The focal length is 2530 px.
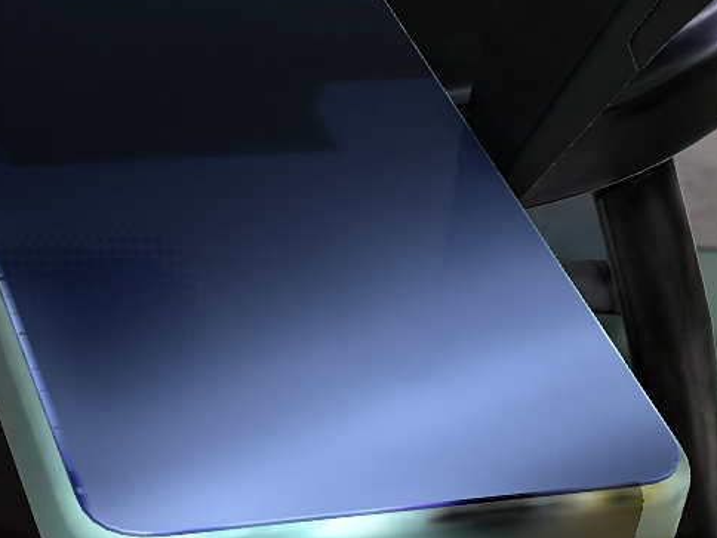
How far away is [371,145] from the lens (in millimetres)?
373

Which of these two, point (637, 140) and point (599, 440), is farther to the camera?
point (637, 140)

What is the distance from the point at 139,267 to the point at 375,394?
0.04 metres

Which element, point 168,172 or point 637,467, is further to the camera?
point 168,172

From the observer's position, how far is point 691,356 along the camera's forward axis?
54.7 cm

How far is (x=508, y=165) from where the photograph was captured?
0.37 metres

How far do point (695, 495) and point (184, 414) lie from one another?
26.2 cm

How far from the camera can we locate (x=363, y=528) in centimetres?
30.4

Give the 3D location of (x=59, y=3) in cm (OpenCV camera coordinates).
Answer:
(-4.6, -4.1, 39.3)

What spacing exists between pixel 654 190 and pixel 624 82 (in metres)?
0.17

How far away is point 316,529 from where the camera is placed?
0.991ft

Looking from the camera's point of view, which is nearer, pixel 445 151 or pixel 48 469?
pixel 48 469

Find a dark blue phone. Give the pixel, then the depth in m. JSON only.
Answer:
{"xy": [169, 357], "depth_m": 0.323}

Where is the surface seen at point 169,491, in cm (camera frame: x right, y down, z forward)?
(-2.2, 2.6, 30.2)

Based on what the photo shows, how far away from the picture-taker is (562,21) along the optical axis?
361mm

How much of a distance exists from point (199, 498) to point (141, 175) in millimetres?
70

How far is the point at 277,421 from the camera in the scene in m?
0.32

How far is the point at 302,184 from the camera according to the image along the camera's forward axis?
361 mm
